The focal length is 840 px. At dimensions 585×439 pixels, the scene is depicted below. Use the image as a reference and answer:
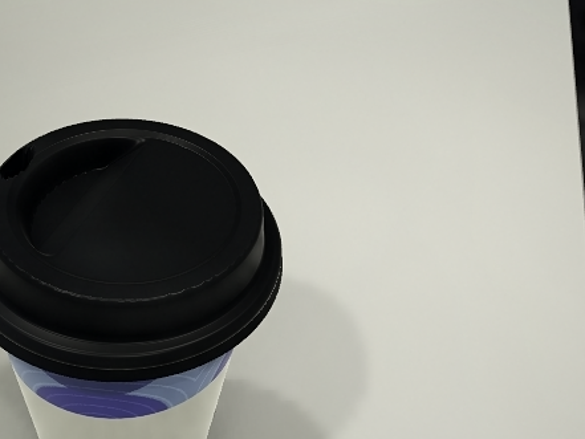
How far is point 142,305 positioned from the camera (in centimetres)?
19.0

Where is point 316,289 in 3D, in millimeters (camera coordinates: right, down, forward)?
(10, 28, 342)

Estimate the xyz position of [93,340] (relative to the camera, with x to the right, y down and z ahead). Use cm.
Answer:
(-4.5, 2.7, 19.4)

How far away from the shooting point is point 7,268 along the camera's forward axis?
19.3 cm

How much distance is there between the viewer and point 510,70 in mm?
483

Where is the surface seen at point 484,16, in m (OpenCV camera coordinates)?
(0.122, -0.129, 0.527)

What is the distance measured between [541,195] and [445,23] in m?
0.158

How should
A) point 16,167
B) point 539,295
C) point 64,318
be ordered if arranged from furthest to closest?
point 539,295, point 16,167, point 64,318

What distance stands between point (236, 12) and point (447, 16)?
0.436 feet

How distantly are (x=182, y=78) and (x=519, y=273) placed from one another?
7.76 inches

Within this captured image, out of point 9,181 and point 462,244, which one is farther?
point 462,244

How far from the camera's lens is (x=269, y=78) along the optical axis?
446 millimetres

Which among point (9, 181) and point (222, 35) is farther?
point (222, 35)

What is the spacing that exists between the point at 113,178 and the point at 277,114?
0.692ft

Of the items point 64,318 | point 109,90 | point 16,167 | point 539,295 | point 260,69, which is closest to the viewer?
point 64,318

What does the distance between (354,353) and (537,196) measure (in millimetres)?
139

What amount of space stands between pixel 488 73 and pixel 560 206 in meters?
0.112

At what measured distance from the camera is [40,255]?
19.7cm

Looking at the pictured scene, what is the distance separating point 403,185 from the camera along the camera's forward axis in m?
0.396

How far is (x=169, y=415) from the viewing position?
22.7 cm

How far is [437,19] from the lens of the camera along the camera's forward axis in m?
0.516

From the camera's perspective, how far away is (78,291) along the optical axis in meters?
0.189

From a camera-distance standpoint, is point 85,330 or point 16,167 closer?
point 85,330
